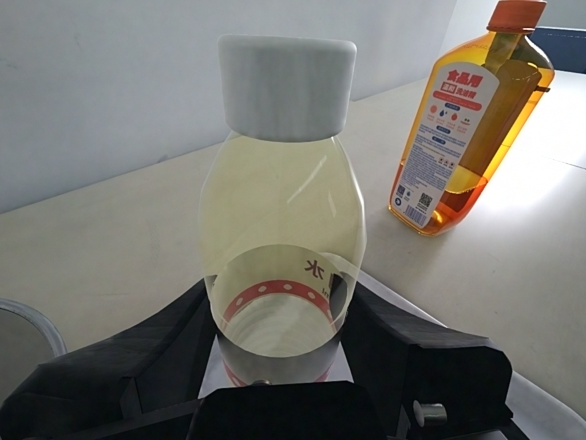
measured distance the orange soap bottle at (476, 85) to the water bottle at (284, 211) - 26.9 centimeters.
the orange soap bottle at (476, 85) distance to camera - 22.9 centimeters.
measured depth of pixel (194, 201) - 37.7 centimeters.
nearer of pixel (212, 91) and the water bottle at (284, 211) - The water bottle at (284, 211).
closest to lens, pixel (157, 309) or pixel (174, 428) - Pixel (174, 428).
